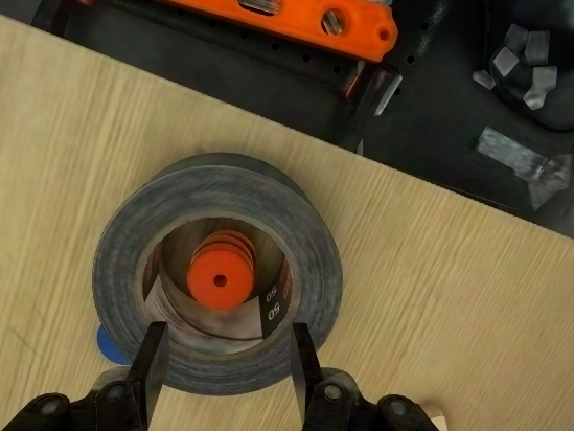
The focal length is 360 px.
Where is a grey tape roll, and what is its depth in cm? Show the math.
Location: (128, 280)
Endpoints: (124, 356), (310, 201)
Apparent size = sqrt((310 - 124)**2 + (356 - 201)**2) = 242 px
Actual size ~ 12.6 cm
Depth = focal length * actual size / apparent size = 360 * 12.6 / 242 = 18.7 cm
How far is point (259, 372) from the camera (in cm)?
19.1
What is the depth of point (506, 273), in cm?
23.3
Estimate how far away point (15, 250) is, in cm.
22.7
